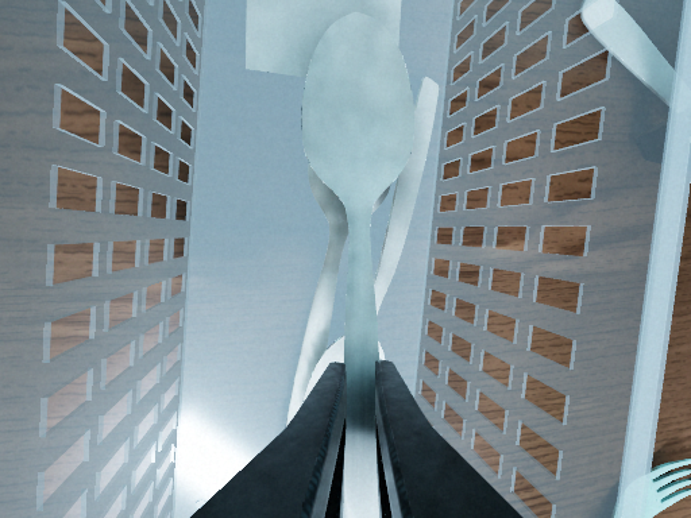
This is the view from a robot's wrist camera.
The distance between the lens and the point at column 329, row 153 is 4.4 in.
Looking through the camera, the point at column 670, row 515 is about 7.6 in away.
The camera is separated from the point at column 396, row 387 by 3.1 in.
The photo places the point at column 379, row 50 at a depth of 4.4 in.
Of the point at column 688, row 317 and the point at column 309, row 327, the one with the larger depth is the point at column 688, row 317.
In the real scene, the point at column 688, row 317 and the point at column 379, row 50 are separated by 8.4 in, point to point.
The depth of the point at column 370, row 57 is 4.5 in.
